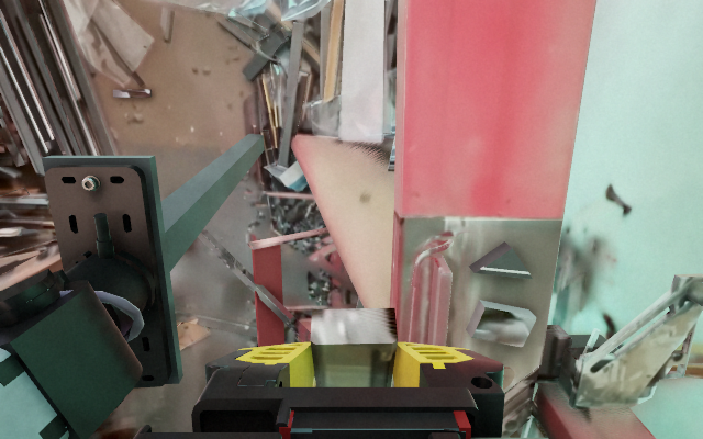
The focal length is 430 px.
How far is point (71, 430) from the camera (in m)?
0.22
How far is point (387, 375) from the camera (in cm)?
19.3
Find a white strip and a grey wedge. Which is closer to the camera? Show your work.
White strip: at (361, 22), depth: about 100.7 cm
Grey wedge: at (490, 261), depth: about 37.8 cm
Compare the depths: 37.8 < 100.7
Closer: grey wedge
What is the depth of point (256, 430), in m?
0.11
